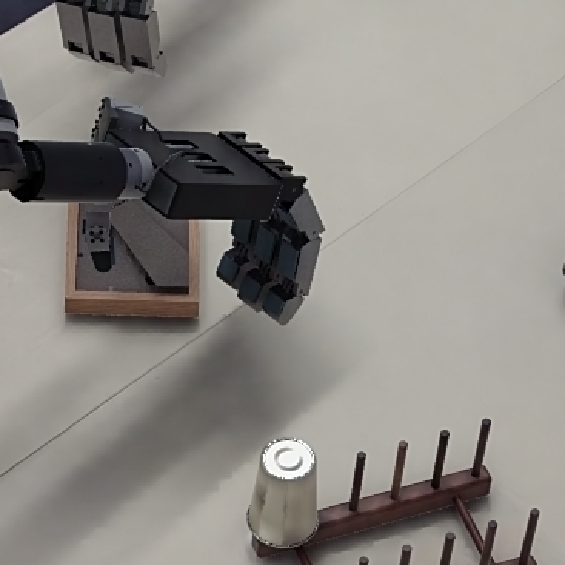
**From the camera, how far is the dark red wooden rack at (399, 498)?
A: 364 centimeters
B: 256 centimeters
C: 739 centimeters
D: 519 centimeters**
B

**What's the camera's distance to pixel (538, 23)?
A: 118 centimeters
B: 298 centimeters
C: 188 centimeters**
B

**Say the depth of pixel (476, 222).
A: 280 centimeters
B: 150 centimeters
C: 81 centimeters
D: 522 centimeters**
A

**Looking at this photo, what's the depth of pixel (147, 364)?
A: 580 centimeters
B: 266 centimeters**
B

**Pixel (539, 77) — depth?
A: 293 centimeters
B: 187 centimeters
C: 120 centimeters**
A

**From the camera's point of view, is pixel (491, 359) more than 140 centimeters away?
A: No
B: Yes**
B

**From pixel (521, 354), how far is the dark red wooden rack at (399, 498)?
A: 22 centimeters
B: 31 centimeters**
A

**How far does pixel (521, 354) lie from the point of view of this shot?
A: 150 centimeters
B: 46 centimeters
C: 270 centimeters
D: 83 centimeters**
C

